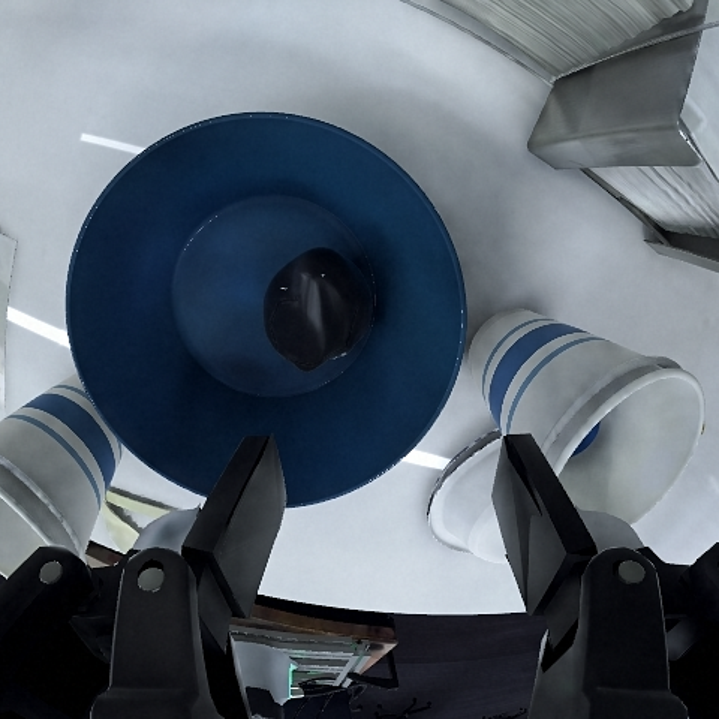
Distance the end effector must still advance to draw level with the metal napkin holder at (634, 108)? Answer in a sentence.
Projected onto the approach axis, the distance from the fingertips to the metal napkin holder at (634, 108) comes to 2.4 inches.
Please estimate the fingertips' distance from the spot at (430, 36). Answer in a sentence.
The gap between the jaw tips and the spot at (430, 36) is about 8.3 inches.
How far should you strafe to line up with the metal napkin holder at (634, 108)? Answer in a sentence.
The TCP must translate sideways to align with the metal napkin holder at (634, 108), by 3.8 inches right.
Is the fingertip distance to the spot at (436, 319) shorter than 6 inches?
Yes
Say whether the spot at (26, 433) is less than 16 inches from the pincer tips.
Yes
